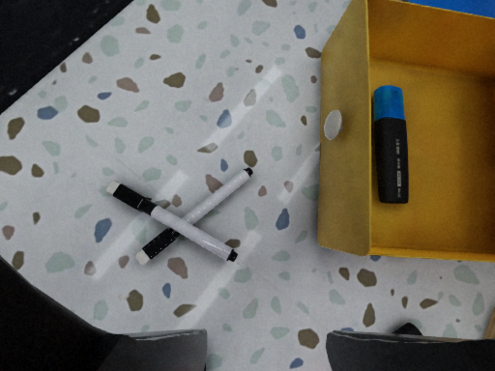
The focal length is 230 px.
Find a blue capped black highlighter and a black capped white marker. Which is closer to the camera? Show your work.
Blue capped black highlighter: pixel (393, 131), depth ≈ 19.8 cm
Black capped white marker: pixel (169, 219), depth ≈ 16.9 cm
Compare the depths: 16.9 < 19.8
Answer: black capped white marker
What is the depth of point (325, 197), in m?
0.19
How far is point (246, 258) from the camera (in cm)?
19.1
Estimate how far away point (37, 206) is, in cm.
17.8
